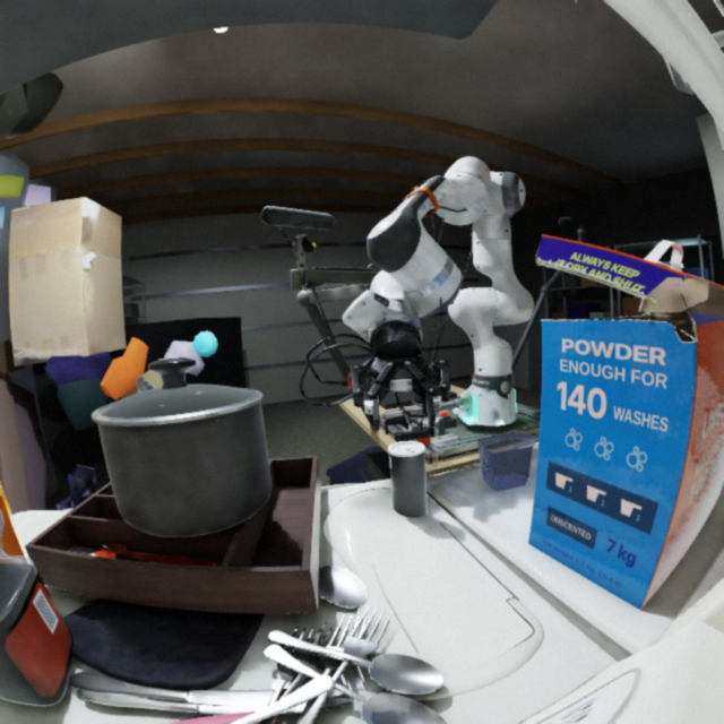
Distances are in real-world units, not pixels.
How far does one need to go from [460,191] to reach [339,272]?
11.29 inches

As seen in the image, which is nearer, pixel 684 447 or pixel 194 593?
pixel 684 447

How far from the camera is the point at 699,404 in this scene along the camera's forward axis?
19.0 cm

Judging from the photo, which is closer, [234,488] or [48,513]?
[234,488]

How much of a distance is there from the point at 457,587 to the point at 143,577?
283 mm

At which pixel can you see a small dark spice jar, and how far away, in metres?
(405,480), 0.407 metres

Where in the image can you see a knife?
(246, 698)

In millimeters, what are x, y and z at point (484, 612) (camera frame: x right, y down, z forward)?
(104, 213, 251)

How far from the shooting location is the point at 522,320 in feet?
3.21

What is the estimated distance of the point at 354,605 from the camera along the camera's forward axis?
277mm

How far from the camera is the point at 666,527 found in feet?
0.65

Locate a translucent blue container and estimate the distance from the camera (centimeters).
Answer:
(511, 453), 46.9 centimeters

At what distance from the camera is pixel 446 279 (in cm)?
57.8

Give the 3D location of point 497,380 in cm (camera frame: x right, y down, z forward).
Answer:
(37.5, 5.2, 97.5)

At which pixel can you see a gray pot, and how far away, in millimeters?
(226, 484), 314 millimeters

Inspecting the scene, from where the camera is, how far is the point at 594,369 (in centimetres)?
27.0

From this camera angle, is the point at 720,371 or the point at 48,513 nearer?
the point at 720,371

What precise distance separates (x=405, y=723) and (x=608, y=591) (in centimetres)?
22.2

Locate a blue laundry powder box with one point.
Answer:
(645, 447)

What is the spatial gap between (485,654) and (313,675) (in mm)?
128

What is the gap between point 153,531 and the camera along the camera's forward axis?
11.27 inches

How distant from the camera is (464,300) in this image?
96.0 cm
